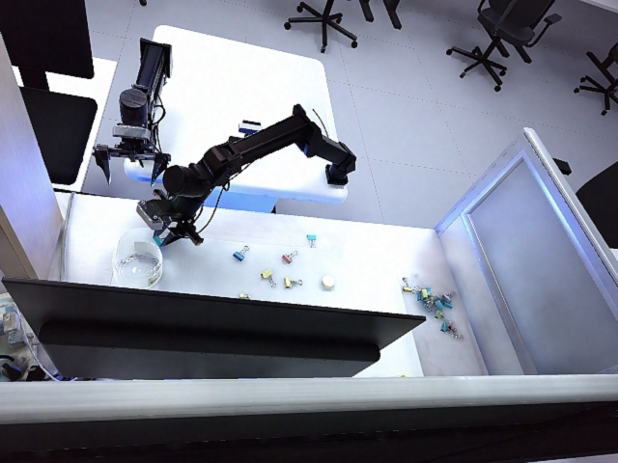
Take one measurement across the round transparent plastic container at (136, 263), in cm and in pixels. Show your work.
Physical size ≈ 9.9 cm
Edges: (112, 263), (161, 263)
Size in the image = 161 - 112 = 49 px
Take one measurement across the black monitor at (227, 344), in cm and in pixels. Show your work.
Physical size ≈ 51.9 cm
Edges: (29, 325), (379, 359)
Size in the image = √((379 - 29)² + (359 - 325)²) = 352 px
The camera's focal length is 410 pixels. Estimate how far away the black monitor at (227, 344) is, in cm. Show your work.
Depth = focal length × physical size / size in the image = 410 × 51.9 / 352 = 60.5 cm
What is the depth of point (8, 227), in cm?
71.6
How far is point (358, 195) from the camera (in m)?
2.478
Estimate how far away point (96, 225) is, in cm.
103.8
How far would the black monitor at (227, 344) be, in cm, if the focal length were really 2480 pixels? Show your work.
Depth = focal length × physical size / size in the image = 2480 × 51.9 / 352 = 365.7 cm
